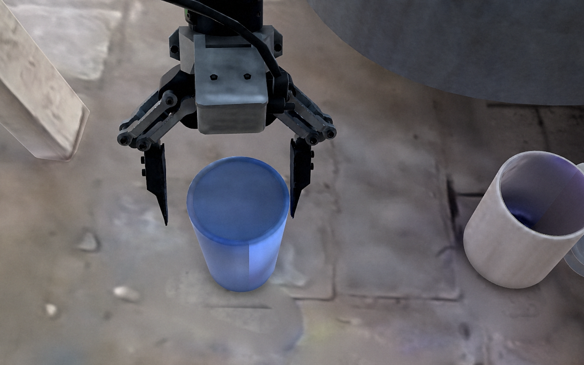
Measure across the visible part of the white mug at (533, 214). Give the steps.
Physical size ≈ 12.2 cm
Endpoints: (493, 282), (567, 159)
Apparent size = sqrt((567 - 493)^2 + (282 - 159)^2) = 144 px
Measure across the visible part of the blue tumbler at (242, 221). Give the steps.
Physical size ≈ 7.3 cm
Endpoints: (197, 239), (289, 204)
Apparent size = sqrt((289 - 197)^2 + (239 - 204)^2) = 98 px
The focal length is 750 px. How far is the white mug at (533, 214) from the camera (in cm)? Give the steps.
Distance = focal length * physical size / apparent size = 750 * 12.2 / 144 = 63.5 cm
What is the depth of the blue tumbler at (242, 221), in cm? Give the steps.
Distance = focal length * physical size / apparent size = 750 * 7.3 / 98 = 55.9 cm
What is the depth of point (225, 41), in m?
0.464
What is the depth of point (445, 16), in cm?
58.0
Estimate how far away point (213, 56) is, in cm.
45.2
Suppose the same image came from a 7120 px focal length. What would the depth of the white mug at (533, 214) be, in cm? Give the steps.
Distance = focal length * physical size / apparent size = 7120 * 12.2 / 144 = 603.2 cm
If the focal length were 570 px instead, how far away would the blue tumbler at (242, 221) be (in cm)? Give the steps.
Distance = focal length * physical size / apparent size = 570 * 7.3 / 98 = 42.5 cm
